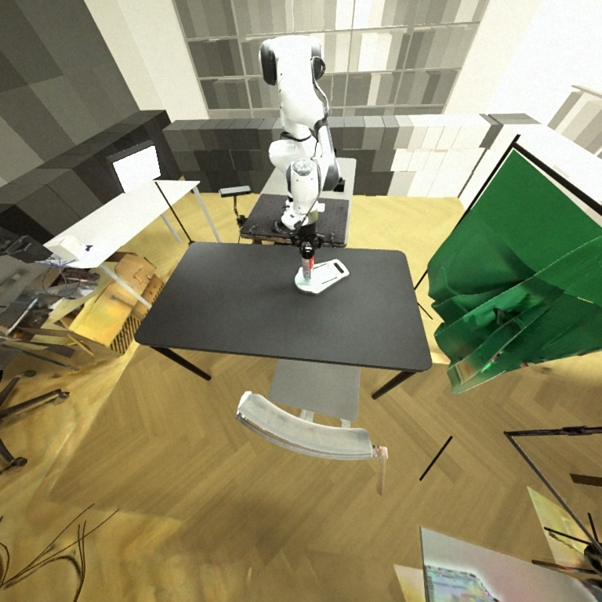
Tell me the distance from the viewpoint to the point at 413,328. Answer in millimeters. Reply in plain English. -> The picture puts the point at 413,328 at a depth of 895 millimeters.
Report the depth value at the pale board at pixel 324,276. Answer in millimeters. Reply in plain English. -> The range from the camera to the pale board at pixel 324,276 is 1061 millimeters.
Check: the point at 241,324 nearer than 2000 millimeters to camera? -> Yep
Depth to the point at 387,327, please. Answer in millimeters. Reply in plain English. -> The range from the camera to the point at 387,327 is 904 millimeters.
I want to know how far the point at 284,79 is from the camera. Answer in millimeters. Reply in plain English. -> In camera coordinates, the point at 284,79 has a depth of 616 millimeters.
